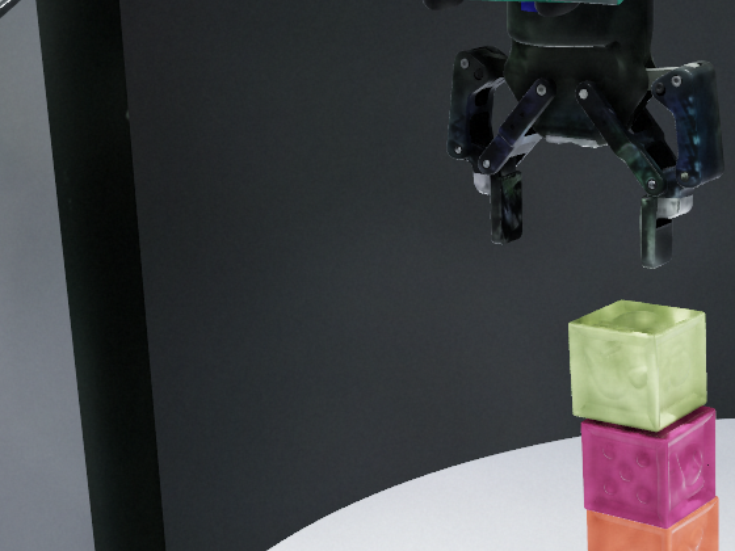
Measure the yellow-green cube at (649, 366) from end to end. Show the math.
Real size ~ 7.5 cm
Edge pixels: (570, 366), (706, 366)
Size in the image = 706 - 570 = 136 px
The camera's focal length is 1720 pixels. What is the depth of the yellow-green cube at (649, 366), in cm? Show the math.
Distance = focal length * real size / size in the image = 1720 * 7.5 / 136 = 94.9 cm
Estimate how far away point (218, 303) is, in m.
2.125
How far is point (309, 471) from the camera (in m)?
2.118
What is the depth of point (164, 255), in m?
2.152
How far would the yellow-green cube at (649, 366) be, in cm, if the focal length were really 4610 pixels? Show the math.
Distance = focal length * real size / size in the image = 4610 * 7.5 / 136 = 254.2 cm
